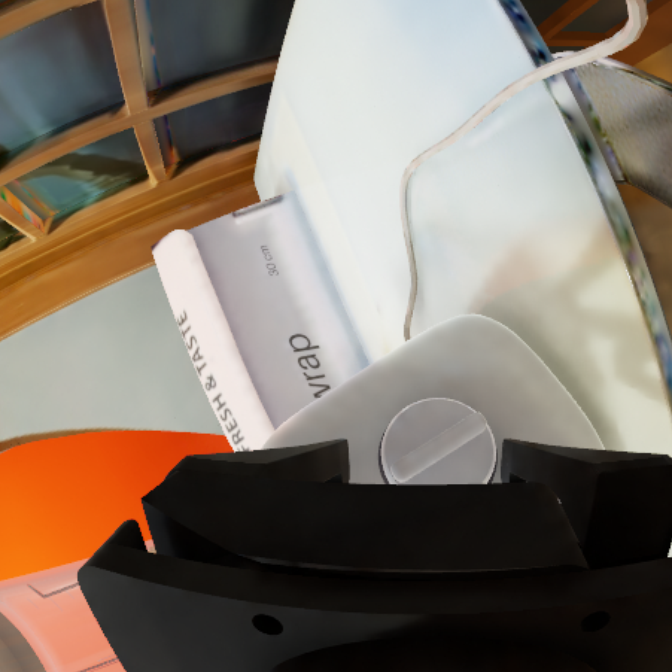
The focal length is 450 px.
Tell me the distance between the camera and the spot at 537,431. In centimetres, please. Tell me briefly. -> I'd estimate 16.3 cm.
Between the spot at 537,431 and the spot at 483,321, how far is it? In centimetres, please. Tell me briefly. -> Looks like 6.0 cm.
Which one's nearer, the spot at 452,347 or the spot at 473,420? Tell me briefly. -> The spot at 473,420 is closest.
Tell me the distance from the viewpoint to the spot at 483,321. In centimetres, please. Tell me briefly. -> 20.2 cm from the camera.
